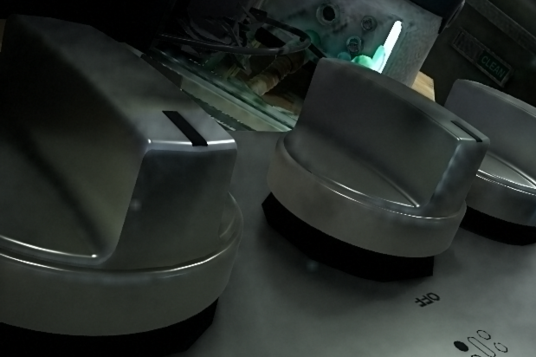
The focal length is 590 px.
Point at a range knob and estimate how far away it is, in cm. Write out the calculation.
Pixel: (379, 132)
Edge pixels: (295, 124), (466, 209)
Size in the image = sqrt((466 - 295)^2 + (209 - 124)^2) = 191 px
True size ≈ 5.1 cm
Depth = focal length * true size / size in the image = 590 * 5.1 / 191 = 15.8 cm
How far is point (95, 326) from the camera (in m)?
0.084
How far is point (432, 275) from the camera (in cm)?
15.7
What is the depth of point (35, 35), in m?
0.094
